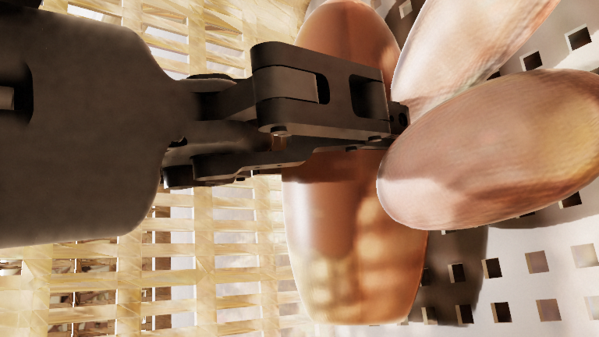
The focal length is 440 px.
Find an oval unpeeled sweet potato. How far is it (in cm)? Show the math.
Position in the image: (497, 146)
Edge pixels: (473, 85), (512, 218)
Apparent size = sqrt((512 - 473)^2 + (218 - 85)^2) = 139 px
Real size ≈ 5.2 cm
Distance = focal length * real size / apparent size = 440 * 5.2 / 139 = 16.5 cm
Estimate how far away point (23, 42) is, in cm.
11.4
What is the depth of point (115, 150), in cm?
12.5
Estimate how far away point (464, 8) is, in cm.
17.5
